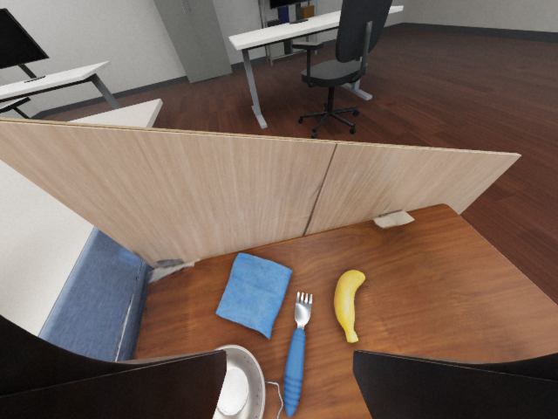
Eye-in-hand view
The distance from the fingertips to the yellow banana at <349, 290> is 219 mm.
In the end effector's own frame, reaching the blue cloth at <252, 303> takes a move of 50 mm to the left, 107 mm down and 202 mm forward.
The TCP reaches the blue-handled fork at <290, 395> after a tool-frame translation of 9 mm to the right, 172 mm down and 116 mm forward.
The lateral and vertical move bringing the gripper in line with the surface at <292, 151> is 12 mm to the right and 131 mm up.
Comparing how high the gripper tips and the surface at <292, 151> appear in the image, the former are lower.
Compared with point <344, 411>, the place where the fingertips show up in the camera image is higher.
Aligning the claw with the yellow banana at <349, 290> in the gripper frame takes 103 mm to the right and 71 mm down.
